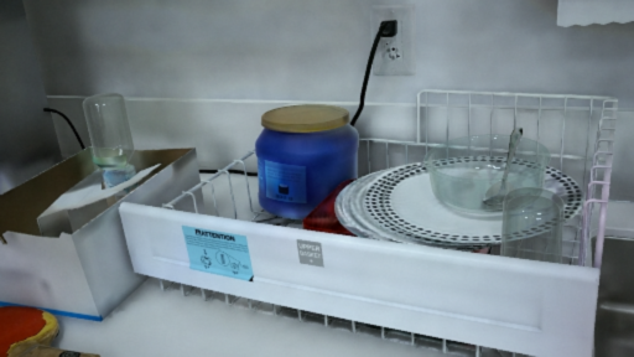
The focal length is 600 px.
> I need to know: is the blue canister located at [282, 193] over 2 meters from the camera?
no
> How distant is the clear bottle located at [110, 158] from the dinner plate located at [375, 212]? [m] Leave out the unit.
0.391
> Let me know the depth of the clear bottle located at [110, 158]. [m] Leave out the unit.
0.874
> Is the dinner plate located at [375, 212] more in the foreground than point [51, 179]?
yes
> closer to camera: point [172, 110] or the white dish rack located at [507, 306]?
white dish rack located at [507, 306]
> depth of point [208, 99]
[m] Leave out the unit.
1.191
> How much is the distance from the white dish rack located at [507, 306] to point [208, 99]? [m] Leave out the unit.
0.780
> is point [155, 78] more distant from the lens than point [505, 32]
yes
